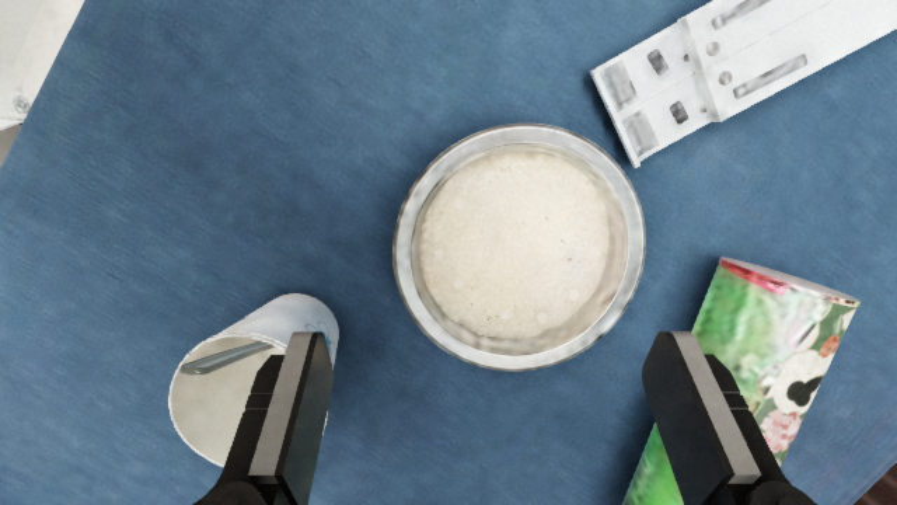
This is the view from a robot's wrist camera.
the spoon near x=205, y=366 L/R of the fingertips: left
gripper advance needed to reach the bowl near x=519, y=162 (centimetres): 14
